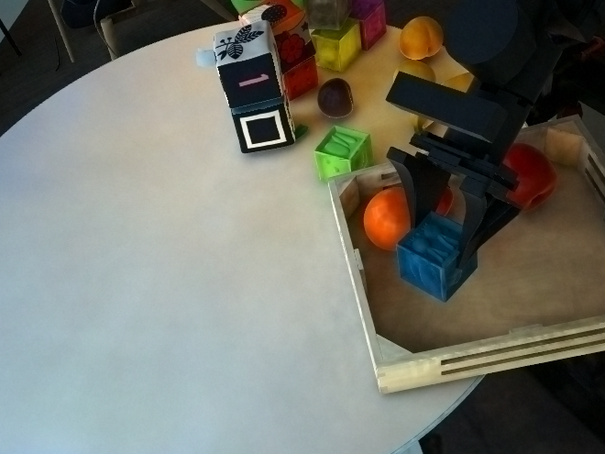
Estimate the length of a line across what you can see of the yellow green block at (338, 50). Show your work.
Real size ~ 6.0 cm
Edge pixels: (335, 30), (342, 70)
Apparent size = sqrt((342 - 335)**2 + (70 - 30)**2) = 41 px
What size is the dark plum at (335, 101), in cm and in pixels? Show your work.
Real size ~ 5.4 cm
Edge pixels: (331, 78), (338, 117)
Apparent size = sqrt((338 - 331)**2 + (117 - 78)**2) = 40 px
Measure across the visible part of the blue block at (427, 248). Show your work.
Real size ~ 7.9 cm
Edge pixels: (408, 230), (464, 282)
Apparent size = sqrt((464 - 408)**2 + (282 - 230)**2) = 76 px
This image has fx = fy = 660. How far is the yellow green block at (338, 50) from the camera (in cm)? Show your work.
Depth = focal length * real size / apparent size = 660 * 6.0 / 41 = 96.6 cm
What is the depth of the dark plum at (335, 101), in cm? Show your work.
Depth = focal length * real size / apparent size = 660 * 5.4 / 40 = 89.1 cm
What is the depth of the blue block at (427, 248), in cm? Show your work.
Depth = focal length * real size / apparent size = 660 * 7.9 / 76 = 68.6 cm
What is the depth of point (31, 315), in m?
0.895
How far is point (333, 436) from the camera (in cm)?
67.9
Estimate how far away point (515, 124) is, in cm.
56.3
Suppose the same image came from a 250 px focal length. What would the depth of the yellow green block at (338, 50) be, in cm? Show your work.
Depth = focal length * real size / apparent size = 250 * 6.0 / 41 = 36.6 cm
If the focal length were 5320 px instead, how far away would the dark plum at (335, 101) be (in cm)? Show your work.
Depth = focal length * real size / apparent size = 5320 * 5.4 / 40 = 718.2 cm
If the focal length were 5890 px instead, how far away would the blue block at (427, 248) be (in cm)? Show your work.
Depth = focal length * real size / apparent size = 5890 * 7.9 / 76 = 612.2 cm
